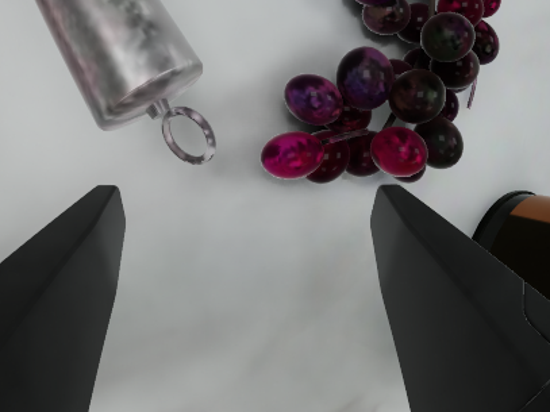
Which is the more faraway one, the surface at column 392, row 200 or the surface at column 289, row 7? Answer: the surface at column 289, row 7
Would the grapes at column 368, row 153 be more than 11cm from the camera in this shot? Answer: yes
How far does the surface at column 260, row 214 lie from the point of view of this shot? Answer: 16.0cm
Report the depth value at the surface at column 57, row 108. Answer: 12.5cm
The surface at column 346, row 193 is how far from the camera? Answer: 17.2cm
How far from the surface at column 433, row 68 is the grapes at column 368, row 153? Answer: 4.1cm
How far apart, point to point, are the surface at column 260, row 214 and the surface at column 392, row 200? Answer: 9.0cm
